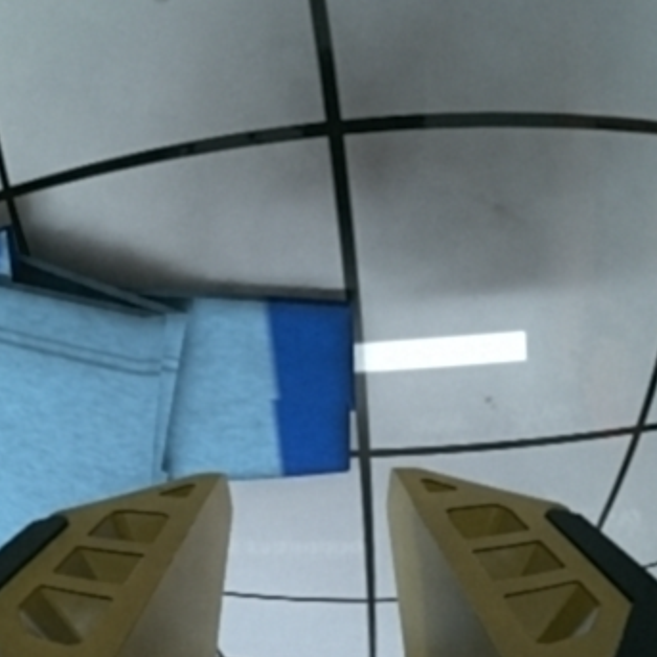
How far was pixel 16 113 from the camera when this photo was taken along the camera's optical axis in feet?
0.335

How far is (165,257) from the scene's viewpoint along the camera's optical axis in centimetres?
12.1

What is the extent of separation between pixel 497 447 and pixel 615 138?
101 millimetres

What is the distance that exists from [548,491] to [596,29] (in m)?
0.150

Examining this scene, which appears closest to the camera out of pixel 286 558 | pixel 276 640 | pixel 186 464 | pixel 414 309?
pixel 414 309

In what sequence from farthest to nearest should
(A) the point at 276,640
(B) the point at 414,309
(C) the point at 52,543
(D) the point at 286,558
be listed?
(A) the point at 276,640, (D) the point at 286,558, (B) the point at 414,309, (C) the point at 52,543

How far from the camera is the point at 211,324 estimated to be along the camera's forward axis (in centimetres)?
12.4

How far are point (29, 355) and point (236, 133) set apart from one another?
0.086 m

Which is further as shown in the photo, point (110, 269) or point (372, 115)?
point (110, 269)

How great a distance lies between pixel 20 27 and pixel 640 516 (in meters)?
0.285

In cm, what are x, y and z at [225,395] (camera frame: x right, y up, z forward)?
(-3.1, -2.0, 13.5)

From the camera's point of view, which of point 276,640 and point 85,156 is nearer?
point 85,156

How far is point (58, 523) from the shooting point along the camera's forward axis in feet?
0.191

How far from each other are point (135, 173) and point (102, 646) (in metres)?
0.109

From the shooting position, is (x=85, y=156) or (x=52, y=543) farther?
(x=85, y=156)

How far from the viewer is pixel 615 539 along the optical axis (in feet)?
0.549

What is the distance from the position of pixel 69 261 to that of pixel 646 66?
0.560 feet

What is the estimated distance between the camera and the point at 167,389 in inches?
5.09

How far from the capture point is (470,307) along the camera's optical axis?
0.122 metres

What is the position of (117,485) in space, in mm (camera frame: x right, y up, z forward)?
(-71, -54, 141)

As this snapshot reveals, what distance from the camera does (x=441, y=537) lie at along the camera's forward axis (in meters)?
0.061

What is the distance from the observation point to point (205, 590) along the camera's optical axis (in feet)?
0.231

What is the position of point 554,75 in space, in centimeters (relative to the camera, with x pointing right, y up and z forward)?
(5.5, 6.0, 9.1)
